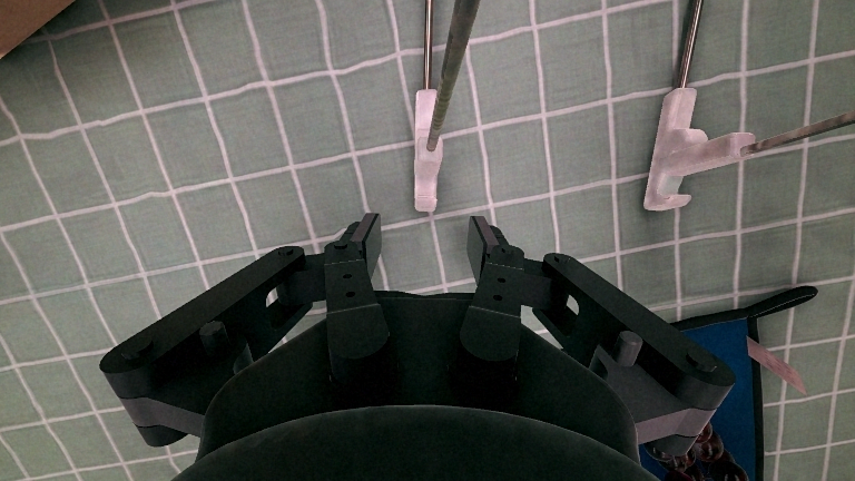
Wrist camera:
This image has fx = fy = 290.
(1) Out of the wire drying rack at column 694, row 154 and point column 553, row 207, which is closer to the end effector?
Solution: point column 553, row 207
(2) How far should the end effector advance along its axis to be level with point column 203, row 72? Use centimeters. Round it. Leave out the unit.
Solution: 5
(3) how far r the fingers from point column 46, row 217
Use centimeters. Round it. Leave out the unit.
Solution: 24
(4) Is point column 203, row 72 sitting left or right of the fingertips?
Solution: left
